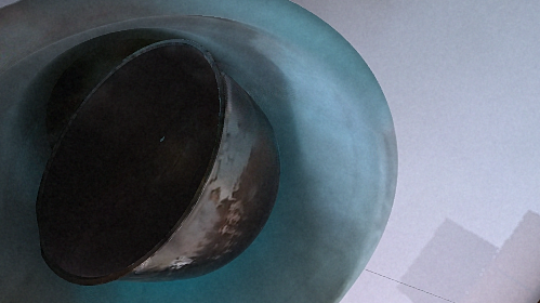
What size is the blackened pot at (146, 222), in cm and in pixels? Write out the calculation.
True span ~ 24.1 cm
Edges: (60, 276), (245, 92)
Span in pixels = sqrt((245 - 60)**2 + (276 - 92)**2) = 261 px
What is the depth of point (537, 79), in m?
1.02
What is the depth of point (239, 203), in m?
0.28
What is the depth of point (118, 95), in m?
0.38
